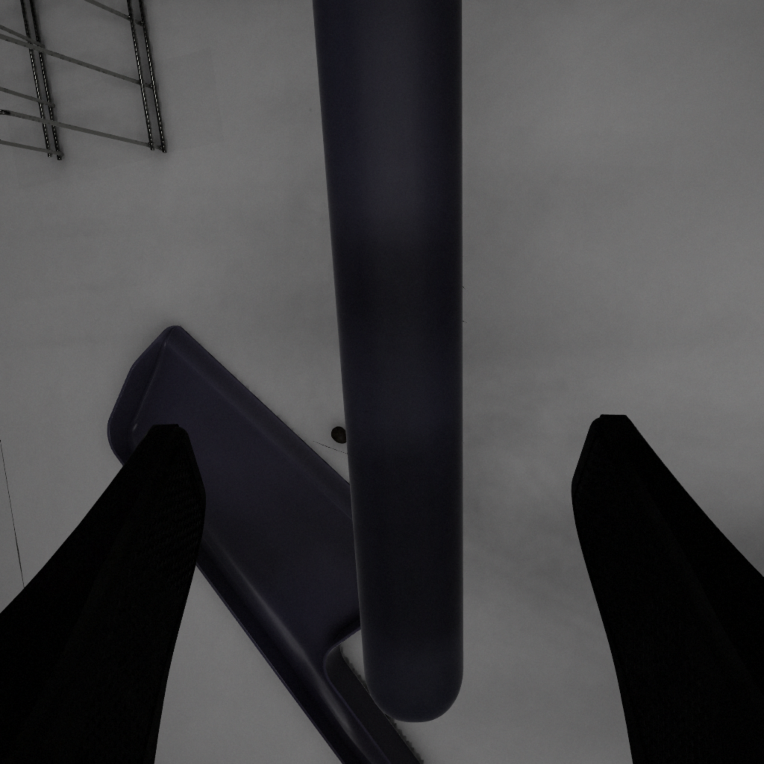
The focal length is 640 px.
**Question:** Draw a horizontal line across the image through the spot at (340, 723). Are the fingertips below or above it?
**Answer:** In the image, the fingertips are above the spot at (340, 723).

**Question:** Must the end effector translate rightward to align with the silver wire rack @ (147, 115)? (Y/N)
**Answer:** N

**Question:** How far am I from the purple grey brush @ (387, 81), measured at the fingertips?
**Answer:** The straight-line distance between the gripper tips and the purple grey brush @ (387, 81) is 6.8 cm.

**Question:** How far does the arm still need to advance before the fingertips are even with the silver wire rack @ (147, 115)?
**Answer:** Only counting the approach direction, the silver wire rack @ (147, 115) is forward of the fingertip plane by 31.0 cm.

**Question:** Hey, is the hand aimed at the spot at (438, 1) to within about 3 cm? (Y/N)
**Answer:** N

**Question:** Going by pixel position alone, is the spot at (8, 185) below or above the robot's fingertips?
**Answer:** In the picture, the spot at (8, 185) is above the robot's fingertips.

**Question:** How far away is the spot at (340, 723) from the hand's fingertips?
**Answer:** Right now, the spot at (340, 723) is 35.0 cm from the gripper tips.

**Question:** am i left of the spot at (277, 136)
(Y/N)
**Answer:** N

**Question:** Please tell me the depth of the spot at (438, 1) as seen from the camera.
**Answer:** The spot at (438, 1) sits 11.4 cm from the camera.

